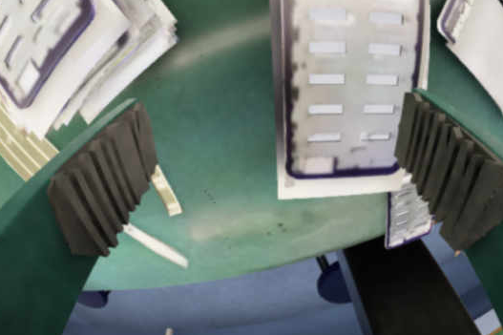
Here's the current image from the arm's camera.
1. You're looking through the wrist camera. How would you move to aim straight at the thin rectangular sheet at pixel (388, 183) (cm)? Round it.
right 8 and down 7
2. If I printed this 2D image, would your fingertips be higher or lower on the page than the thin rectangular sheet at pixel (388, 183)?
higher
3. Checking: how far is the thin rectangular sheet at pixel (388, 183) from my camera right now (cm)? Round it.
17
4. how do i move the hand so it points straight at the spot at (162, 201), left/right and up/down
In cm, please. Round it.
left 12 and down 15
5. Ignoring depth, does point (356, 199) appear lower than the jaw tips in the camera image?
yes
